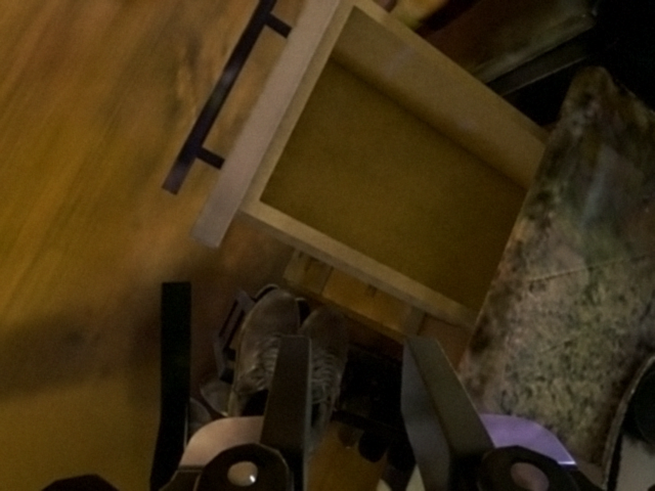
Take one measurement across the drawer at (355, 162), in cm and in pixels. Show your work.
Actual size ≈ 18.6 cm
Edge pixels: (317, 258), (409, 28)
Size in pixels = √((409 − 317)² + (258 − 28)²) = 248 px
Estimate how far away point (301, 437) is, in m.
0.06
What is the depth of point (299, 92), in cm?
27.1
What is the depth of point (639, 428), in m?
0.31
